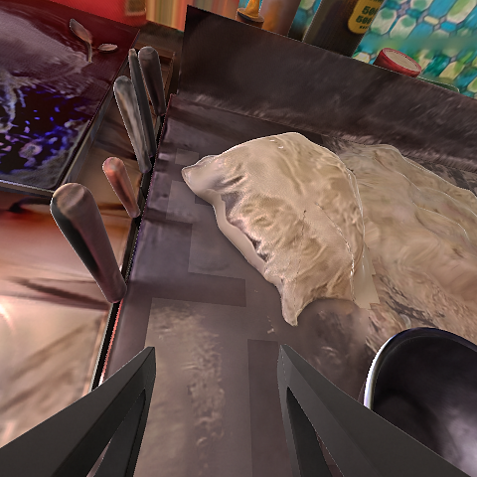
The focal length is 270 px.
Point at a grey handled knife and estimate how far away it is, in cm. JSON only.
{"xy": [123, 90], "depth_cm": 27.9}
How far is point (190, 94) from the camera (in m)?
0.457
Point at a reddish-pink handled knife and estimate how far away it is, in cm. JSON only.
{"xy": [121, 180], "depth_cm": 25.6}
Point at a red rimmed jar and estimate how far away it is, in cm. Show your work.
Pixel: (404, 65)
Opposite edges: (377, 55), (421, 69)
Size in pixels = √((421 - 377)² + (69 - 55)²) = 46 px
Physical size ≈ 7.3 cm
Distance from the camera = focal length · physical size / size in pixels = 270 · 7.3 / 46 = 42.8 cm
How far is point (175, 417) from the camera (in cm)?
21.8
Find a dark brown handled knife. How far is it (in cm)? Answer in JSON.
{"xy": [153, 69], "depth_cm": 35.0}
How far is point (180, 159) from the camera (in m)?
0.379
